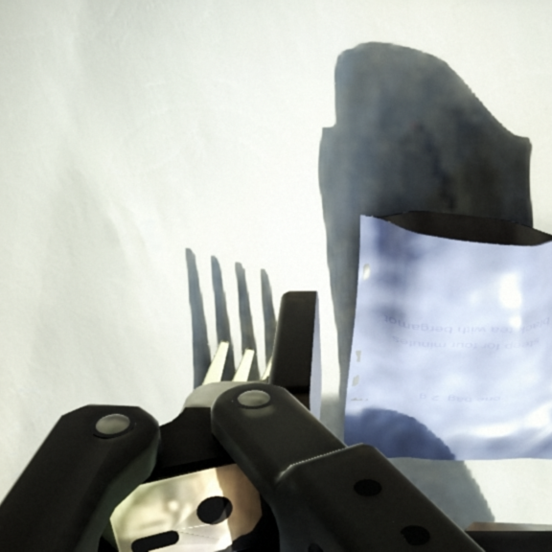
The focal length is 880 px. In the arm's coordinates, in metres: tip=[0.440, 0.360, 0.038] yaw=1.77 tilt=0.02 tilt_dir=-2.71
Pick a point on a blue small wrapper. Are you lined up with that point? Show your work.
Blue small wrapper: at (453, 375)
Spot straight below the gripper: (485, 292)
Gap right in the picture: about -0.004 m
Gap up in the picture: about -0.027 m
Picture right, in the arm's axes = (cos(yaw), sin(yaw)) = (cos(1.77), sin(1.77)) = (-0.198, 0.980)
Picture up, in the arm's axes = (-sin(yaw), cos(yaw)) = (-0.980, -0.198)
Move = gap right * picture right + gap up * picture up = -0.004 * (-0.198, 0.980) + (-0.027) * (-0.980, -0.198) = (0.027, 0.001) m
New position = tip + move = (0.440, 0.360) + (0.027, 0.001) = (0.467, 0.361) m
Distance to move = sqrt(0.027^2 + 0.001^2) = 0.027 m
Lined up (within 0.02 m)? 0.027 >= 0.02, so no
